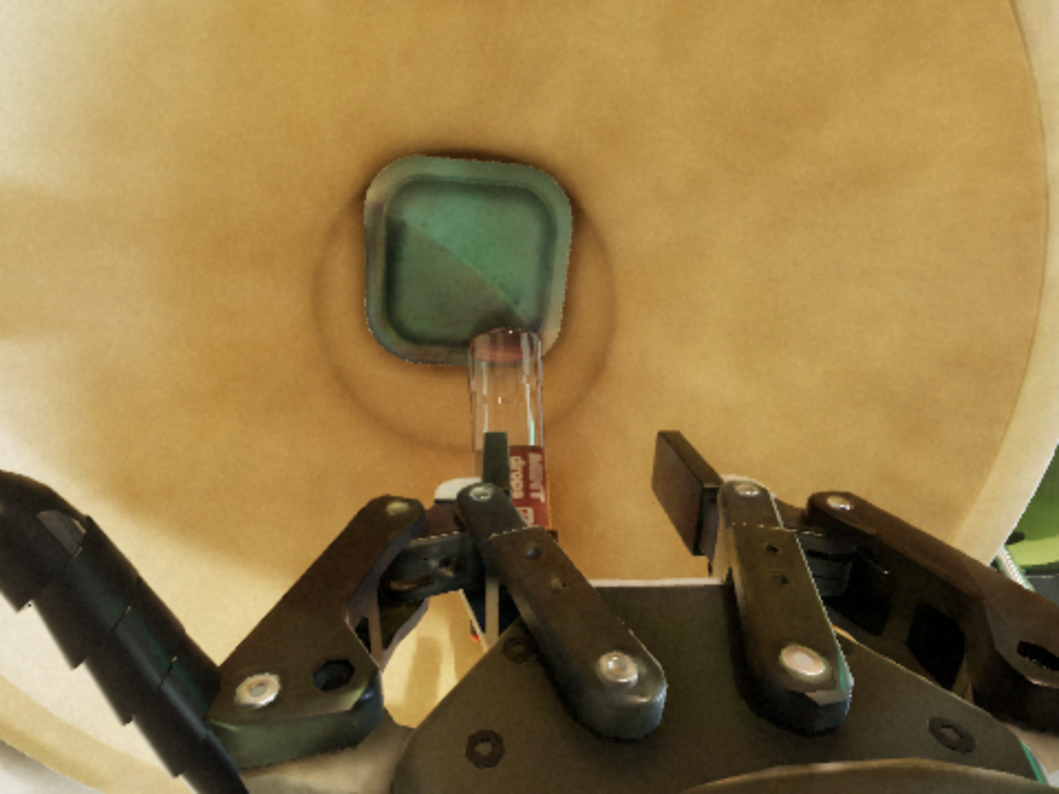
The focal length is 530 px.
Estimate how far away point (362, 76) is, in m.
0.19
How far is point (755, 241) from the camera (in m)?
0.19
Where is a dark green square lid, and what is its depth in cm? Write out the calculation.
Position in the image: (475, 256)
Endpoints: (364, 261), (569, 261)
Apparent size = 569 − 364 = 205 px
Physical size ≈ 9.2 cm
Distance from the camera = focal length × physical size ÷ apparent size = 530 × 9.2 ÷ 205 = 23.8 cm
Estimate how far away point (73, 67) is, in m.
0.14
